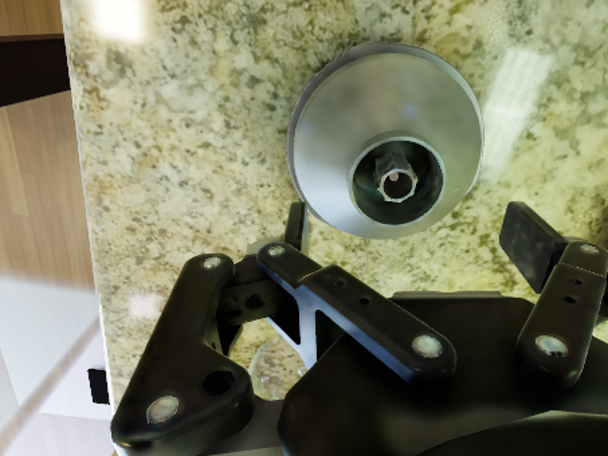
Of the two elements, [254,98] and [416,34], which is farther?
[254,98]

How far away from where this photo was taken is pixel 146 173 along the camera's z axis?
0.301m

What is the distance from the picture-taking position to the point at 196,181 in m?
0.301

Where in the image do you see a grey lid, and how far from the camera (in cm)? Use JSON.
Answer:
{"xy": [400, 176], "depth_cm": 22.0}

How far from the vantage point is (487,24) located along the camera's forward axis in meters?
0.227

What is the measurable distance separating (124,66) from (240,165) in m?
0.100

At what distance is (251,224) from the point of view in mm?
316

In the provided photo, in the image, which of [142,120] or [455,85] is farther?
[142,120]

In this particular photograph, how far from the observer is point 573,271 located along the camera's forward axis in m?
0.087

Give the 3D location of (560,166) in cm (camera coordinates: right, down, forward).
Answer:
(20.7, -4.9, 26.6)

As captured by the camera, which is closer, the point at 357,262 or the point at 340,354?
the point at 340,354

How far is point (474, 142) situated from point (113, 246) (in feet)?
1.007

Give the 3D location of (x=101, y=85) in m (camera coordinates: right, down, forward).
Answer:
(-0.140, -0.100, 0.271)

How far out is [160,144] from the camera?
0.946 ft

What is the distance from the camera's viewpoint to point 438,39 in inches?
9.22

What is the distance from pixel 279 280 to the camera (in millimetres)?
103

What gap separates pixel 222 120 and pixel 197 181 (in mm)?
56

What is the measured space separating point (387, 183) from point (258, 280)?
135 millimetres
